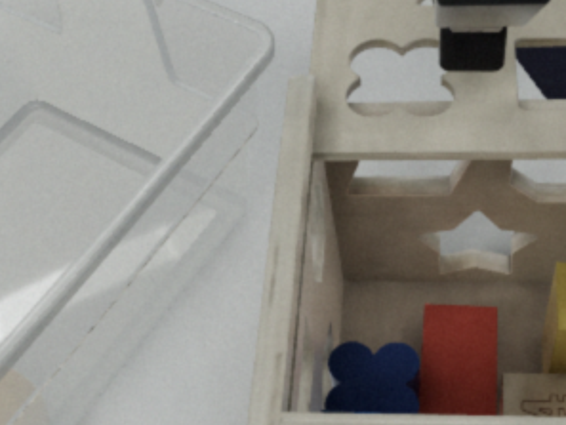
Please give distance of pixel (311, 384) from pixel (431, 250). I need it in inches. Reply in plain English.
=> A straight line from pixel (311, 384) to pixel (431, 250) would be 4.1 inches long.
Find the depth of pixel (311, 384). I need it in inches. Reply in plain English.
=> Along the camera's viewing axis, pixel (311, 384) is 13.6 inches out.
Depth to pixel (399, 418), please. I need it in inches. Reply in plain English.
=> Judging by eye, pixel (399, 418) is 10.8 inches from the camera.
